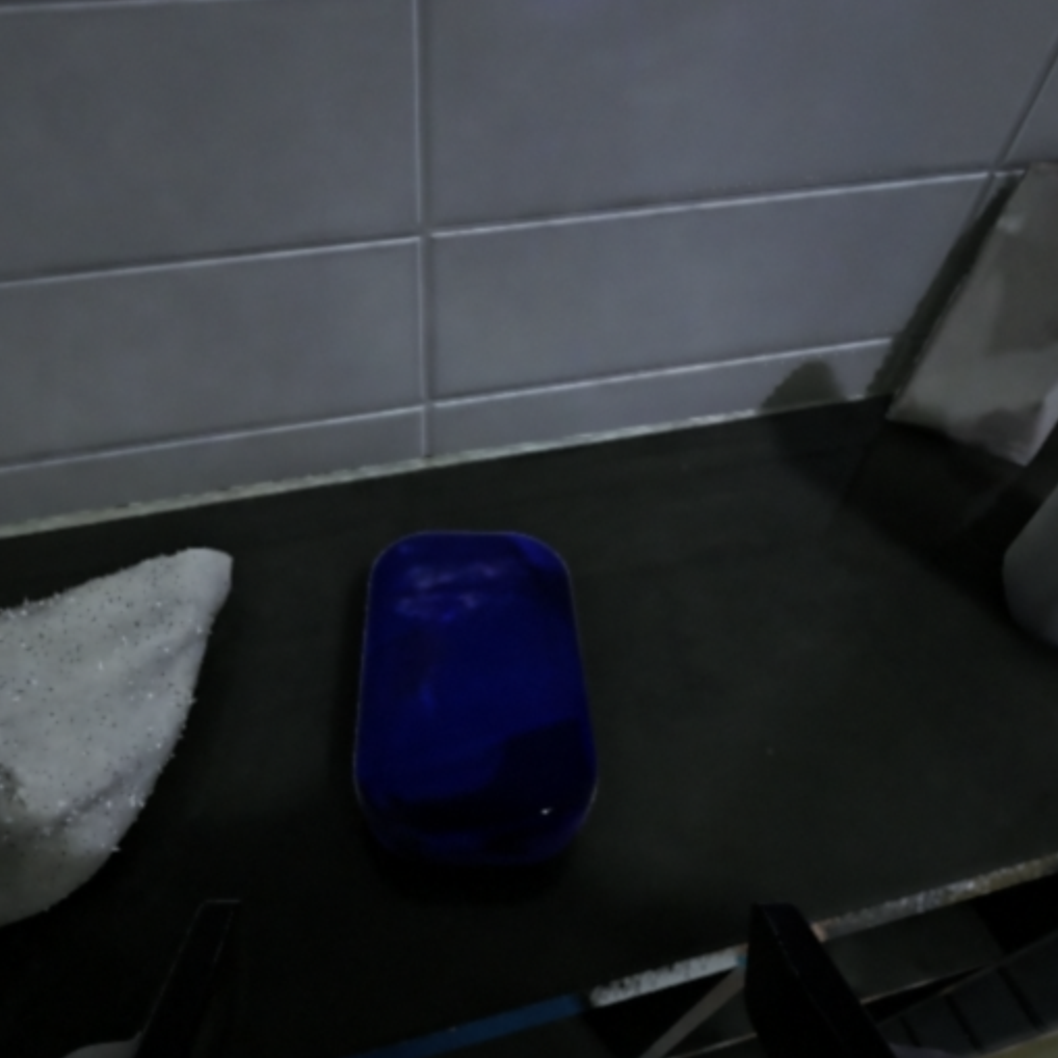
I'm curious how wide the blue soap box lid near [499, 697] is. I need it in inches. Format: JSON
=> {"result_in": 2.7}
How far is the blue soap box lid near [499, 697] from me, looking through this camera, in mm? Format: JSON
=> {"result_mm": 231}
